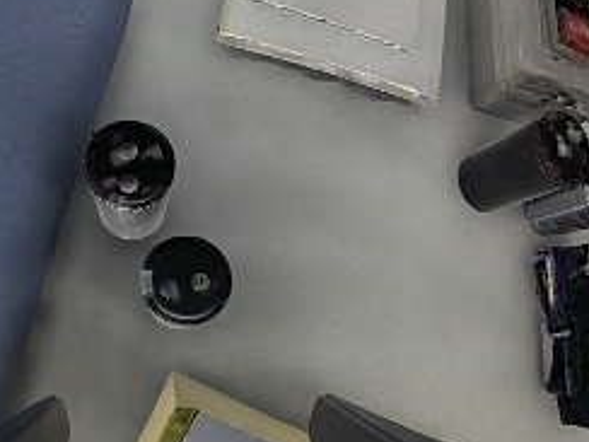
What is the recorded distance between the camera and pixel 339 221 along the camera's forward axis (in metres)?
0.22

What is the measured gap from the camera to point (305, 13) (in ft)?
0.67

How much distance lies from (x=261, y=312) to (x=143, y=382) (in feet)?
0.17

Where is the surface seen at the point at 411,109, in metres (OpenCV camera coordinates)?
(0.054, -0.050, 0.237)

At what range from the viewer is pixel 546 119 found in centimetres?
18.5

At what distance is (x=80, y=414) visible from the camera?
0.604ft

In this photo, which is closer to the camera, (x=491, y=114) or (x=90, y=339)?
(x=90, y=339)

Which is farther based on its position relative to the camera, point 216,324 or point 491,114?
point 491,114

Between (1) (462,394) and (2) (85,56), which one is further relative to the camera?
(1) (462,394)

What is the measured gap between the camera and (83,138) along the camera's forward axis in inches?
7.03

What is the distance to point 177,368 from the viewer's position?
19.6cm

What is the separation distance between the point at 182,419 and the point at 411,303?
0.13 metres

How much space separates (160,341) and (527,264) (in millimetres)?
170

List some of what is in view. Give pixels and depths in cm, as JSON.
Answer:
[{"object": "dark capacitor", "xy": [175, 295], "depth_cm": 15.0}, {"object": "grey switch box", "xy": [508, 18], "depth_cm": 21.0}]

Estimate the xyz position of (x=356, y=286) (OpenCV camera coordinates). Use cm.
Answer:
(2.5, 2.6, 21.8)

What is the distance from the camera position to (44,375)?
18.3 cm

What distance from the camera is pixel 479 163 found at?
0.724 feet

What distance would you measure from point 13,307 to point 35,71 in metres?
0.08
